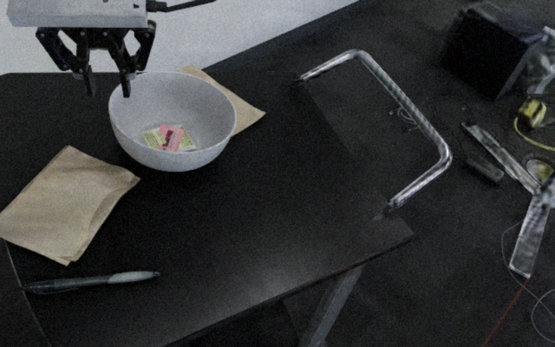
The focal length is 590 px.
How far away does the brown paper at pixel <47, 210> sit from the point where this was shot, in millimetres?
710 mm

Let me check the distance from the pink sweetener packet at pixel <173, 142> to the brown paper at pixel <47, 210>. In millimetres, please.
197 mm

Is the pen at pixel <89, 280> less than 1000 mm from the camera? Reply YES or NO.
YES

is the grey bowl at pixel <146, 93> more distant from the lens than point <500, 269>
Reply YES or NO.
NO

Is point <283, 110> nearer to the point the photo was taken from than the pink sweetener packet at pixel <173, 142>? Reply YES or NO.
NO

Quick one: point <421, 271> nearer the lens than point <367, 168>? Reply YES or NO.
YES

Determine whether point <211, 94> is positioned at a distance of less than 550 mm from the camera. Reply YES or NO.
NO

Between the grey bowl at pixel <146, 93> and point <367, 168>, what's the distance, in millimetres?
1658 mm

